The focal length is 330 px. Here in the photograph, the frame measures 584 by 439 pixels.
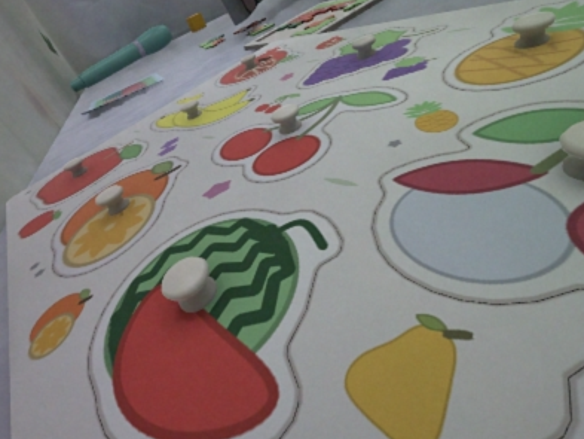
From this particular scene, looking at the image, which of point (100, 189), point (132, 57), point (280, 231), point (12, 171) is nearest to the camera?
point (280, 231)

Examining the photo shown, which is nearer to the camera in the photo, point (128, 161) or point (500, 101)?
point (500, 101)

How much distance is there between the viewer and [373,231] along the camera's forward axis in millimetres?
72

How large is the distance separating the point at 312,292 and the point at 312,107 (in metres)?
0.092

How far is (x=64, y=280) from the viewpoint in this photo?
0.099 metres

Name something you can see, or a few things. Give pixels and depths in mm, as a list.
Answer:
- fruit peg puzzle board [393,338]: 53 mm

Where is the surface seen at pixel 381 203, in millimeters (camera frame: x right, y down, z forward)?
(20, -4, 77)

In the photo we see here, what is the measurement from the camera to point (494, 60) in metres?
0.111

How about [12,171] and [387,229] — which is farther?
[12,171]

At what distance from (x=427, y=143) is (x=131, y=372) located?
0.284ft

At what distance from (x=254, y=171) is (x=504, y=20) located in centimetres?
11.7

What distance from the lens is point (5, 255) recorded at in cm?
15.0

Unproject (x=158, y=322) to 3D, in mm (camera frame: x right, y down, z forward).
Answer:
(-30, 22, 72)

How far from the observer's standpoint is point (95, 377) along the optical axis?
0.067 m

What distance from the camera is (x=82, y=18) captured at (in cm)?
71.8

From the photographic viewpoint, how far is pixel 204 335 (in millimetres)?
65

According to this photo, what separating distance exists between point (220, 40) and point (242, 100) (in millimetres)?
322

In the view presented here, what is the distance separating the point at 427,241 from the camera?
0.212ft
